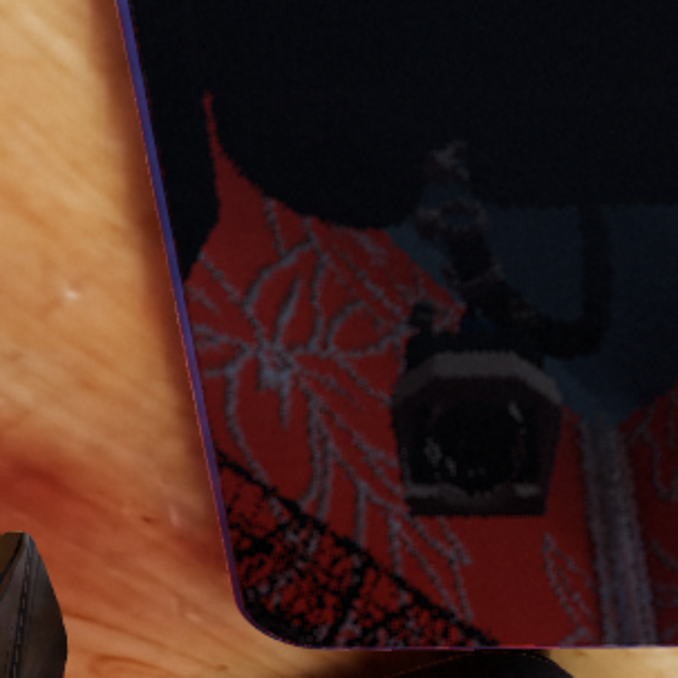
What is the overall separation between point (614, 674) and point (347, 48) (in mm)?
122

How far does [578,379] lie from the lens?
13.9 cm

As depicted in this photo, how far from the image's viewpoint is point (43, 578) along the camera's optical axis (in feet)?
0.427

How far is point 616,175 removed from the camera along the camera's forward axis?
0.121 m

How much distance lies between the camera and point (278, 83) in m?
0.118

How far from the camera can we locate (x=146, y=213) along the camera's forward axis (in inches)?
5.58

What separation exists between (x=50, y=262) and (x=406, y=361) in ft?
0.139

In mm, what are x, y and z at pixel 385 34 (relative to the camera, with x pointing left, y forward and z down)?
(-4, 114, -27)

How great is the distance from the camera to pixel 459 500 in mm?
154

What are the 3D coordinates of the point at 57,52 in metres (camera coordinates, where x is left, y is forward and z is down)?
(0.028, 0.129, -0.028)

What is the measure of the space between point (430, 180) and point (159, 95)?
2.7 cm

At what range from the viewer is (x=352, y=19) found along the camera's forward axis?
0.370 ft

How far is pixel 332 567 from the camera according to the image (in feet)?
0.537

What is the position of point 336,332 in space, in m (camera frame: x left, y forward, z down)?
(0.000, 0.137, -0.001)

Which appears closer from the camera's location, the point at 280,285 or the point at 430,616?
the point at 280,285

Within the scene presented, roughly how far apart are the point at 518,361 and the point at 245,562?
0.049 m

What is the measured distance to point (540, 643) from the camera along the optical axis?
17.2 centimetres
